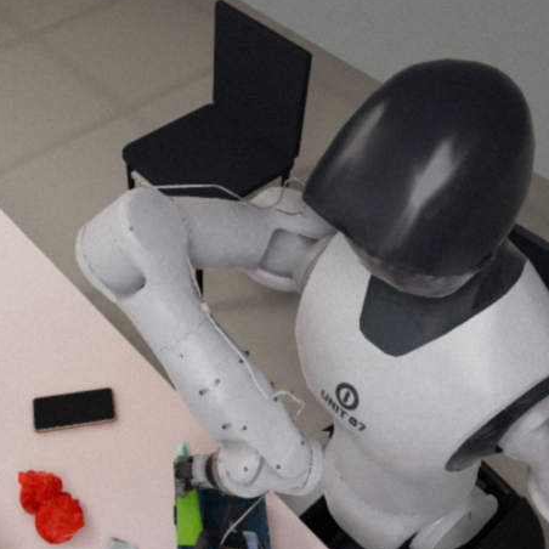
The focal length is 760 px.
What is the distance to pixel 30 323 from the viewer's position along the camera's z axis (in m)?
1.558

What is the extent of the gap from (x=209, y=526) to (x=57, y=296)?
625mm

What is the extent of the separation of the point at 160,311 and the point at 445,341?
0.315m

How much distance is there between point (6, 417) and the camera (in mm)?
1398

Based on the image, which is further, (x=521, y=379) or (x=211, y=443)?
(x=211, y=443)

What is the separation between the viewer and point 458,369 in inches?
33.73

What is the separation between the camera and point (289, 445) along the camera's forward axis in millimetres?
873

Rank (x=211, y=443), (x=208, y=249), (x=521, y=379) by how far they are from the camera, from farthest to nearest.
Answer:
(x=211, y=443) → (x=208, y=249) → (x=521, y=379)

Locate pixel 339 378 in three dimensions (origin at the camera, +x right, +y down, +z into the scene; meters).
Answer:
(0.076, 0.127, 0.926)

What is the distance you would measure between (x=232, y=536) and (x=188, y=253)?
0.404 meters

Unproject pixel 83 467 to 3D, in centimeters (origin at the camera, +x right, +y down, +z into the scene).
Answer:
(-35.2, 35.6, 134.2)

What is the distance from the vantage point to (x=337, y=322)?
92.8 cm

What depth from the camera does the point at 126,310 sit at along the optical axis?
33.88 inches

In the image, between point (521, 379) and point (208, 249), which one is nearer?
point (521, 379)

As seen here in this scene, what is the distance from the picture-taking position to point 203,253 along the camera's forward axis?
93.4cm

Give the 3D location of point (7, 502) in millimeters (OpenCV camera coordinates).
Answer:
(-476, 408, 1280)

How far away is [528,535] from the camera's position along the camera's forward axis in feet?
5.833

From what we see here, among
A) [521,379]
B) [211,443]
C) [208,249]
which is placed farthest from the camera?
[211,443]

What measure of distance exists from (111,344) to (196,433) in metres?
0.276

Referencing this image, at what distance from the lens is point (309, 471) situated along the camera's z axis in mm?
900

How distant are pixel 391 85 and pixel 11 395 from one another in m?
1.046

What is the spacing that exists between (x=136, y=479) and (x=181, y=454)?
0.821ft
